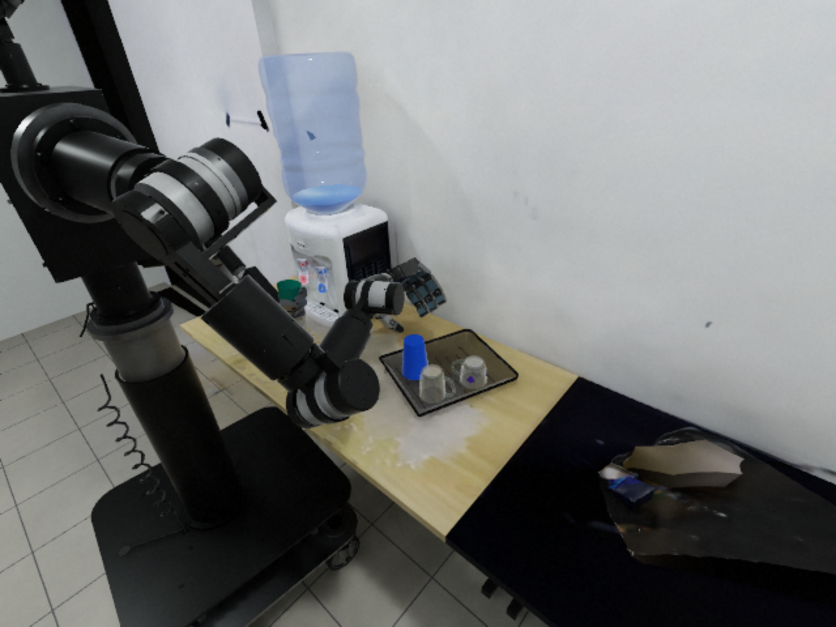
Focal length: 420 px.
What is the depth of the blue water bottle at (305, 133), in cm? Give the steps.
True size ≈ 24.4 cm
Edge pixels: (274, 137), (361, 128)
Apparent size = √((361 - 274)² + (137 - 128)²) = 87 px
Depth = focal length · true size / apparent size = 420 · 24.4 / 87 = 117.8 cm
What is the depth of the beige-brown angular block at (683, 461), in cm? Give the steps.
True size ≈ 8.3 cm
Edge pixels: (683, 443), (683, 487)
Apparent size = 487 - 443 = 44 px
Depth = focal length · true size / apparent size = 420 · 8.3 / 44 = 79.2 cm
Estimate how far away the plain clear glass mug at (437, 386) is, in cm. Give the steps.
True size ≈ 10.4 cm
Edge pixels: (437, 364), (437, 404)
Apparent size = 404 - 364 = 40 px
Depth = focal length · true size / apparent size = 420 · 10.4 / 40 = 109.2 cm
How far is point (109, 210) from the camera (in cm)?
57.2
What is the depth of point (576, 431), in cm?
103.1
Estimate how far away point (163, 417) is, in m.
1.004
